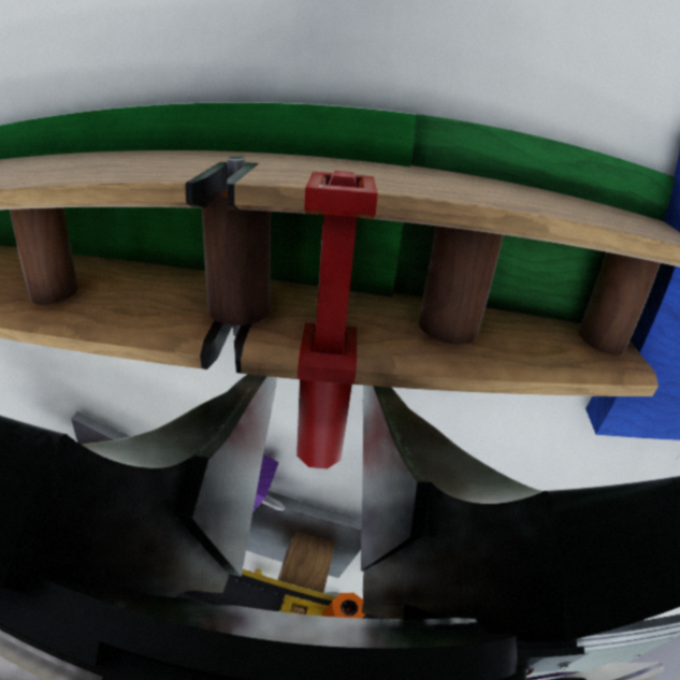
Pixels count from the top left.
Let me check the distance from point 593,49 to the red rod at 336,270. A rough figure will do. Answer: Just about 0.11 m.
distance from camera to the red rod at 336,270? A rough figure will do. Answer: 0.10 m from the camera.
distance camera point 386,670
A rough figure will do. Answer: Maybe 0.02 m.
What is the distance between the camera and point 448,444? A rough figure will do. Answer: I'd say 0.08 m.
